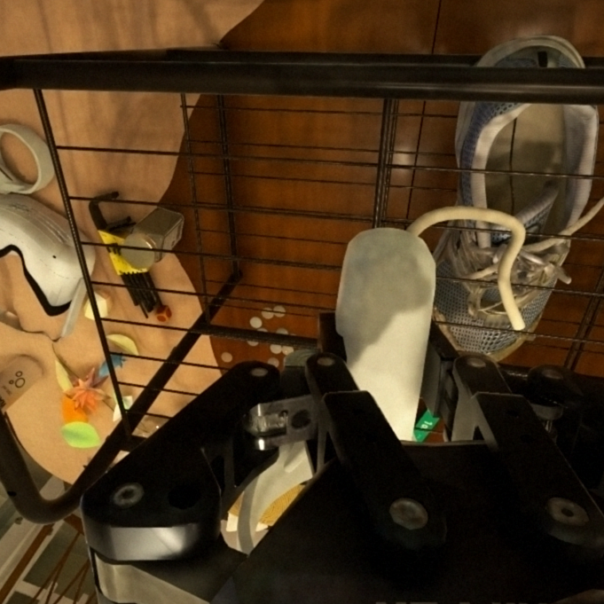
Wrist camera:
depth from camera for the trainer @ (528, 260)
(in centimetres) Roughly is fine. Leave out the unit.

28

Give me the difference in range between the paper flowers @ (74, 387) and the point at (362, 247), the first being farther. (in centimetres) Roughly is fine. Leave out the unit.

64

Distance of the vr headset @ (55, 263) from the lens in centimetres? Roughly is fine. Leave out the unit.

59

